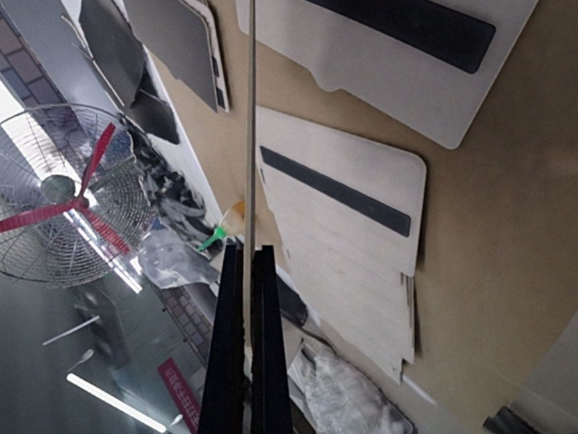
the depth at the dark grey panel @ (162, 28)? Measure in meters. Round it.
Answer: 0.52 metres
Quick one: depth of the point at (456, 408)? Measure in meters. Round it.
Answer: 0.56 metres
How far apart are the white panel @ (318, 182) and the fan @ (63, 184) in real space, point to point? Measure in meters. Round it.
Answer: 1.37 metres
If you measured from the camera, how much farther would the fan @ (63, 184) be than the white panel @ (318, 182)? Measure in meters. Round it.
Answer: 0.91 metres
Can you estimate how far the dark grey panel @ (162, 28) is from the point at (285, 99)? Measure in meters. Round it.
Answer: 0.28 metres
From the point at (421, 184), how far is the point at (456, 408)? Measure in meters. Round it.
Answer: 0.43 metres
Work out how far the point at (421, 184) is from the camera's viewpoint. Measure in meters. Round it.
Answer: 0.32 metres
